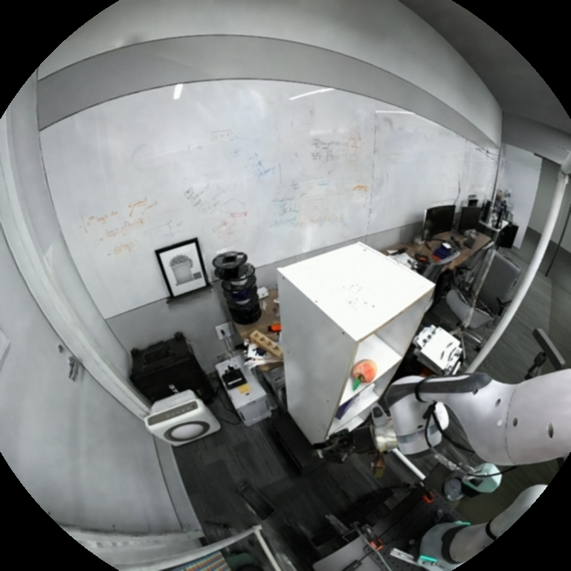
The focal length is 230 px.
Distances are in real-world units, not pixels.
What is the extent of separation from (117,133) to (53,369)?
113.8 centimetres

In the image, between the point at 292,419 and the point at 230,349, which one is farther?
the point at 230,349

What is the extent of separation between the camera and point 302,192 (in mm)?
1415

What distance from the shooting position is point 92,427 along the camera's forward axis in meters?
0.68

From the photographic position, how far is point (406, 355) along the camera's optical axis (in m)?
1.91

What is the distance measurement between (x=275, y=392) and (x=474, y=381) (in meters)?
1.71

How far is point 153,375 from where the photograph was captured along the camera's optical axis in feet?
4.07

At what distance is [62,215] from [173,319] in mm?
984

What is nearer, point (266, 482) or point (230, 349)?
point (266, 482)

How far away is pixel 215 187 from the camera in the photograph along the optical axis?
1.13m

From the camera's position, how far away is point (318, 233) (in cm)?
166.2

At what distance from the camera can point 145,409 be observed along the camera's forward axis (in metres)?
1.25

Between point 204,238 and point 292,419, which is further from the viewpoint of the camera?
point 204,238

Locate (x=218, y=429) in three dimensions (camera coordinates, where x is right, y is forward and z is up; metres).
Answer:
(-0.490, 1.395, -1.059)

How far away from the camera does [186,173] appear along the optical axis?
3.334 ft

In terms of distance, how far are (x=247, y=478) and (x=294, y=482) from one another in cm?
31.1

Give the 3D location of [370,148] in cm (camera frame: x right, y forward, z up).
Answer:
(66.4, 146.7, 107.0)

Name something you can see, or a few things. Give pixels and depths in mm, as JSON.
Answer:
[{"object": "air purifier", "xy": [171, 413], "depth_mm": 1097}, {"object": "white shelf", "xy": [355, 322], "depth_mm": 424}, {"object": "padded chair", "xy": [469, 317], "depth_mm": 1581}]
